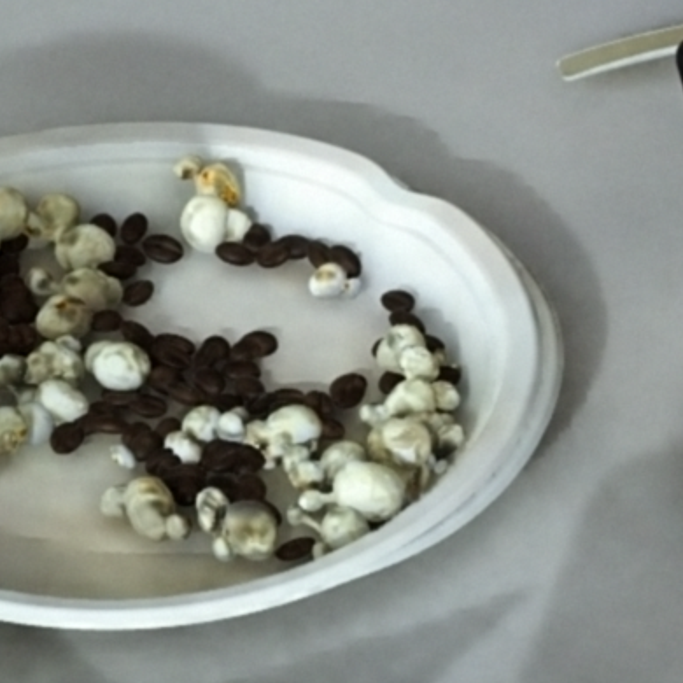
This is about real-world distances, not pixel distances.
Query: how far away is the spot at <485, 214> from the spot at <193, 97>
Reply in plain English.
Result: roughly 4.2 inches
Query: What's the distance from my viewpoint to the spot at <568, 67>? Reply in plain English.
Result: The depth is 45.8 inches.
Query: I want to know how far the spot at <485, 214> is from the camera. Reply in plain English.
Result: Roughly 43.4 inches from the viewpoint.
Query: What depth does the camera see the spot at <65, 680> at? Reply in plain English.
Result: It's 36.8 inches away.
